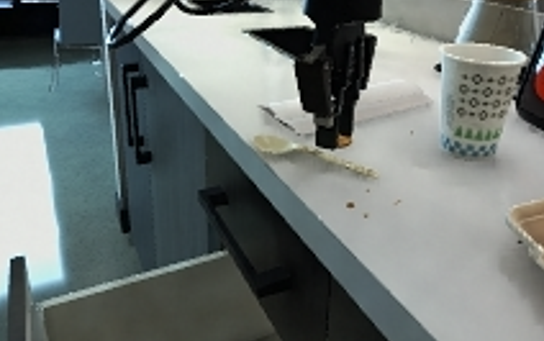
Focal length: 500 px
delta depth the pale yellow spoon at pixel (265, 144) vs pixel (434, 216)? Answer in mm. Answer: Approx. 118 millimeters
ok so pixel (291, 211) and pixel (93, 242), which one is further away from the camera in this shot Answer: Pixel (93, 242)
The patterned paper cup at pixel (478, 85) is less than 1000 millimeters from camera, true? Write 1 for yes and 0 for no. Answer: 1
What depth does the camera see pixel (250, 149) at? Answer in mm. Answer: Approx. 556 millimeters
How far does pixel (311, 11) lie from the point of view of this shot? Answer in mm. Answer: Approx. 417 millimeters
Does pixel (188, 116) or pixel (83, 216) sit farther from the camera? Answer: Pixel (83, 216)
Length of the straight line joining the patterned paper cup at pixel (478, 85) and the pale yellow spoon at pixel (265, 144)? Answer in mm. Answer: Approx. 234 millimeters
